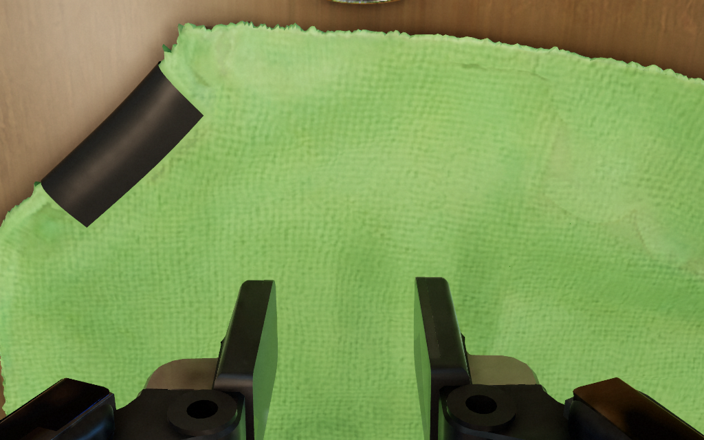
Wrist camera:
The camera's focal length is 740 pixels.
Could you tell me how far to the left or right the point at column 100, row 207 is from the fingers? No need to be exact. Answer: Left by 7 centimeters
Advance the TCP 10 centimeters along its approach direction: would it remain short of the point at column 199, row 212? True or false? Answer: False
Looking at this frame, how far are the fingertips from the point at column 577, row 236? No need to be exact. Answer: About 9 centimeters
Could you tell me how far to the left or right the point at column 199, row 212 is from the fingers? No need to be exact. Answer: Left by 4 centimeters
How far past the fingertips, in the pointing direction, is the point at column 100, row 207? No need to be exact. Answer: About 5 centimeters
